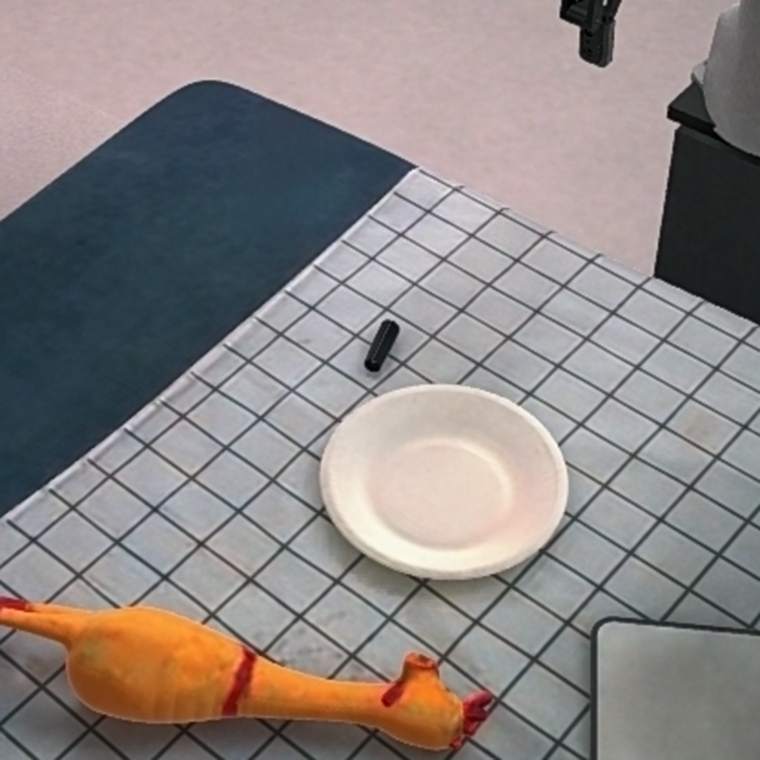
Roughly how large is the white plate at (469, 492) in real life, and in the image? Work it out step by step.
Physical span ≈ 17.8 cm
Opposite edges: (318, 482), (568, 482)
Span in the image = 568 - 318 = 250 px
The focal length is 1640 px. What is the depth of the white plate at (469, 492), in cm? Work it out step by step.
Distance = focal length × physical span / span in the image = 1640 × 17.8 / 250 = 116.8 cm
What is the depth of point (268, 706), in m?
1.03
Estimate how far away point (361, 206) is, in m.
1.42
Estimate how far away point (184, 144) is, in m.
1.50
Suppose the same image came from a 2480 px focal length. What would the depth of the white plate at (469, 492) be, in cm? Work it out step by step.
Distance = focal length × physical span / span in the image = 2480 × 17.8 / 250 = 176.6 cm
